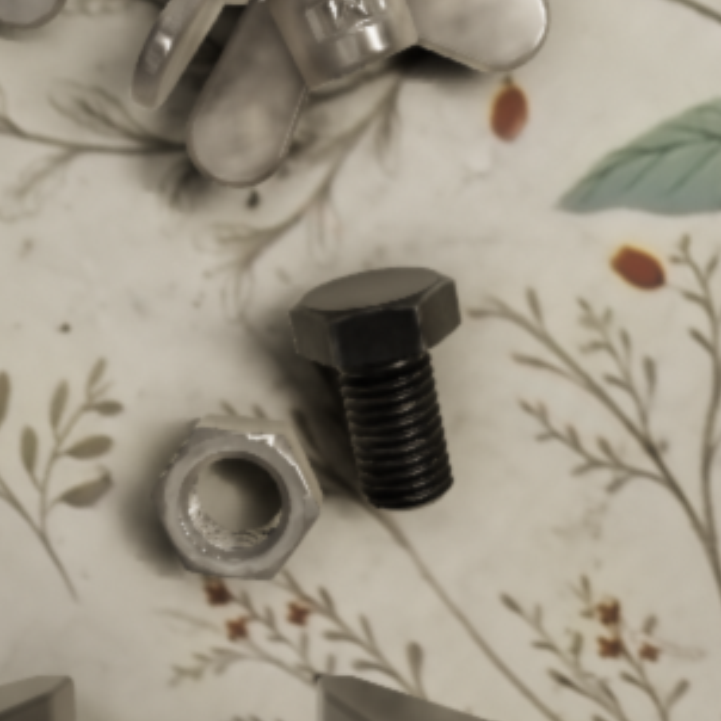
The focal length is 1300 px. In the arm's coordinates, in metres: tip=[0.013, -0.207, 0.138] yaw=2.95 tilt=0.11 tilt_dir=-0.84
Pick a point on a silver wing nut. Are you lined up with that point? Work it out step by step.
Silver wing nut: at (249, 89)
Going straight down, the gripper lands at: (247, 549)
Gap right in the picture ≈ 0.001 m
Gap up in the picture ≈ 0.069 m
Picture right, in the arm's axes = (cos(yaw), sin(yaw)) = (cos(2.95), sin(2.95)) = (-0.982, 0.190)
Picture up, in the arm's axes = (-sin(yaw), cos(yaw)) = (-0.190, -0.982)
Move = gap right × picture right + gap up × picture up = 0.001 × (-0.982, 0.190) + 0.069 × (-0.190, -0.982) = (-0.014, -0.068) m
Goal = tip + move = (0.013, -0.207) + (-0.014, -0.068) = (-0.001, -0.275) m
Distance to move = √((-0.014)² + (-0.068)²) = 0.069 m
Lined up (within 0.02 m)? 0.069 ≥ 0.02, so no
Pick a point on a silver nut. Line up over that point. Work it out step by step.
Silver nut: at (261, 438)
Going straight down, the gripper lands at: (247, 549)
Gap right in the picture ≈ 0.002 m
Gap up in the picture ≈ 0.018 m
Picture right, in the arm's axes = (cos(yaw), sin(yaw)) = (cos(2.95), sin(2.95)) = (-0.982, 0.190)
Picture up, in the arm's axes = (-sin(yaw), cos(yaw)) = (-0.190, -0.982)
Move = gap right × picture right + gap up × picture up = 0.002 × (-0.982, 0.190) + 0.018 × (-0.190, -0.982) = (-0.005, -0.017) m
Goal = tip + move = (0.013, -0.207) + (-0.005, -0.017) = (0.008, -0.224) m
Distance to move = √((-0.005)² + (-0.017)²) = 0.018 m
Lined up before the move (within 0.02 m)? 0.018 < 0.02, so yes
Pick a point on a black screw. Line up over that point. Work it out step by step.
Black screw: at (404, 442)
Going straight down, the gripper lands at: (247, 549)
Gap right in the picture ≈ 0.023 m
Gap up in the picture ≈ 0.019 m
Picture right, in the arm's axes = (cos(yaw), sin(yaw)) = (cos(2.95), sin(2.95)) = (-0.982, 0.190)
Picture up, in the arm's axes = (-sin(yaw), cos(yaw)) = (-0.190, -0.982)
Move = gap right × picture right + gap up × picture up = 0.023 × (-0.982, 0.190) + 0.019 × (-0.190, -0.982) = (-0.026, -0.014) m
Goal = tip + move = (0.013, -0.207) + (-0.026, -0.014) = (-0.013, -0.221) m
Distance to move = √((-0.026)² + (-0.014)²) = 0.030 m
Lined up before the move (within 0.02 m)? 0.030 ≥ 0.02, so no
